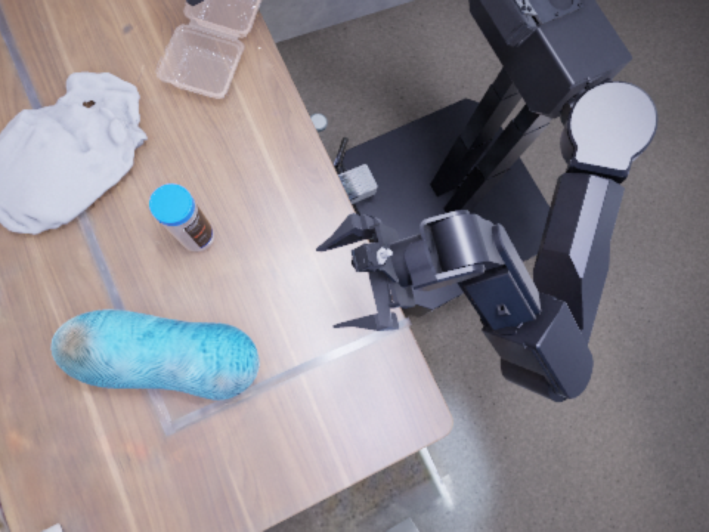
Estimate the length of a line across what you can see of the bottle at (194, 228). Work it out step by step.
True size ≈ 6.1 cm
Opposite edges: (177, 240), (208, 220)
Size in the image = √((208 − 177)² + (240 − 220)²) = 37 px
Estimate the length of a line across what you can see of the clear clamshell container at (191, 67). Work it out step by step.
True size ≈ 13.4 cm
Opposite edges: (176, 28), (242, 52)
Size in the image = √((242 − 176)² + (52 − 28)²) = 70 px
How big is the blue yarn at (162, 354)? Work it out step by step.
True size ≈ 32.5 cm
Opposite edges: (51, 342), (259, 365)
Size in the image = √((259 − 51)² + (365 − 342)²) = 209 px
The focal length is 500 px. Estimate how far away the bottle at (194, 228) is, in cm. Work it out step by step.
Distance = focal length × true size ÷ size in the image = 500 × 6.1 ÷ 37 = 82.4 cm
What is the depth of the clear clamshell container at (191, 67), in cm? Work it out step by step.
Distance = focal length × true size ÷ size in the image = 500 × 13.4 ÷ 70 = 95.7 cm
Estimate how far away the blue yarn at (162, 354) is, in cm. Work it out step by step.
Distance = focal length × true size ÷ size in the image = 500 × 32.5 ÷ 209 = 77.8 cm
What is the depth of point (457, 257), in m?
0.557
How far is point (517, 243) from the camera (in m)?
1.683
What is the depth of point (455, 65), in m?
2.101
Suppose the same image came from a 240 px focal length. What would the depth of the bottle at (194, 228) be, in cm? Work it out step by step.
Distance = focal length × true size ÷ size in the image = 240 × 6.1 ÷ 37 = 39.6 cm
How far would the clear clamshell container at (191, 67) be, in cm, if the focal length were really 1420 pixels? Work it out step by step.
Distance = focal length × true size ÷ size in the image = 1420 × 13.4 ÷ 70 = 271.8 cm
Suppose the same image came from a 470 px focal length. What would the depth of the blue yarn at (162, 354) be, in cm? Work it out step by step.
Distance = focal length × true size ÷ size in the image = 470 × 32.5 ÷ 209 = 73.1 cm
